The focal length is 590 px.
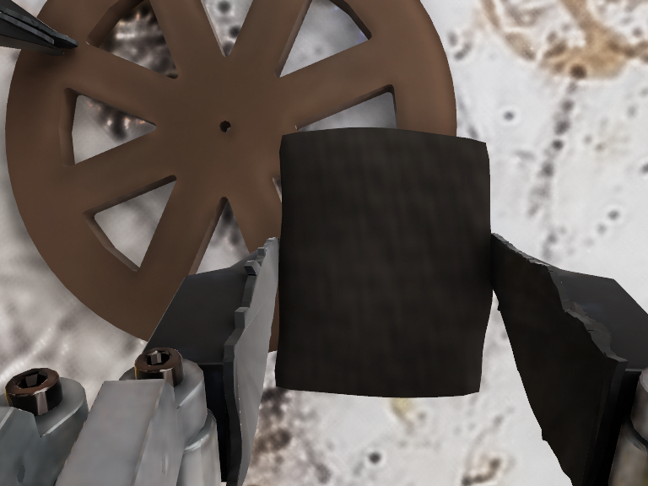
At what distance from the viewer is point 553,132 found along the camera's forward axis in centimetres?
17.1

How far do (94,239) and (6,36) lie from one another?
0.057 meters

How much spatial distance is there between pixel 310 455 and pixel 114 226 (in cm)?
8.9

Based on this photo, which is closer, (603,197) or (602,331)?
(602,331)

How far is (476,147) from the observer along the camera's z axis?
0.423 ft

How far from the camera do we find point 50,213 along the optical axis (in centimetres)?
17.1

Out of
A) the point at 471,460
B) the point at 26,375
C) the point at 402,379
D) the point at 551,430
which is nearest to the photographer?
the point at 26,375

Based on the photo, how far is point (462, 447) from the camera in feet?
0.554

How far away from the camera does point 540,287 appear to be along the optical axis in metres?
0.095

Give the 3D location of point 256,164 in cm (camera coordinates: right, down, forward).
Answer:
(-1.9, -2.2, 16.7)

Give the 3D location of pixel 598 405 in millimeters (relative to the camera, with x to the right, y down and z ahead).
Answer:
(34, 20, 74)

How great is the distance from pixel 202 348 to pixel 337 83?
4.27 inches

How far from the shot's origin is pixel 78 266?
17.0 cm

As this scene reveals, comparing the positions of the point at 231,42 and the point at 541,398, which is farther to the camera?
the point at 231,42

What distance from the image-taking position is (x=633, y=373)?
0.072m

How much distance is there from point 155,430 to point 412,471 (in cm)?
13.2

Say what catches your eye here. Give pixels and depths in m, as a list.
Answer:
- dark brown curved block (378, 274): 0.123 m

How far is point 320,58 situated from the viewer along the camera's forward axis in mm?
176
